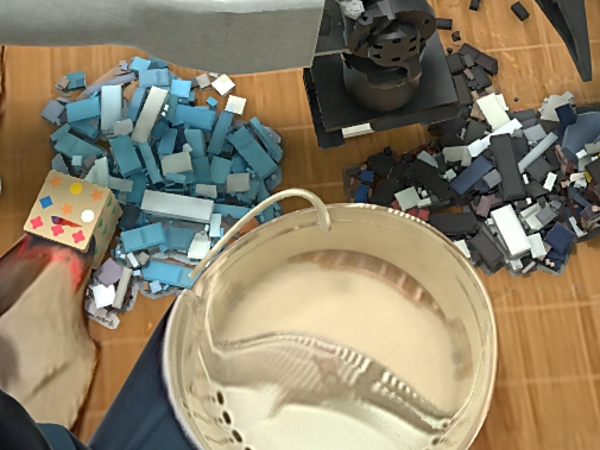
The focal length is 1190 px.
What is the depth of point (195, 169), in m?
1.014
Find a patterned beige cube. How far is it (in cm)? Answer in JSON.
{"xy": [81, 204], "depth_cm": 96.6}
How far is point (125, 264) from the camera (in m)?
1.000
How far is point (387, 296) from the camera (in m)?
0.972
